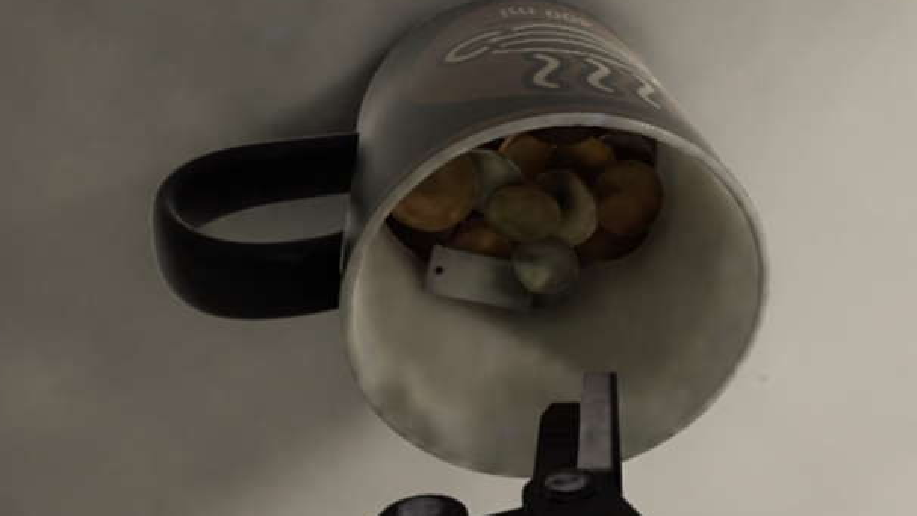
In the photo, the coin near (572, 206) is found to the left of the gripper.
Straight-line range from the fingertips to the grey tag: 10.3 cm.
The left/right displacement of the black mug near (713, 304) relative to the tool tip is 0.5 cm left.
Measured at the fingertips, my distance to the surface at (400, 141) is 8.9 cm.
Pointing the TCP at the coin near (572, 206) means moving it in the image up.
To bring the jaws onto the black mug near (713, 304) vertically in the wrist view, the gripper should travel 0.4 cm up.
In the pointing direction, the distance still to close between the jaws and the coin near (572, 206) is 8.0 cm.
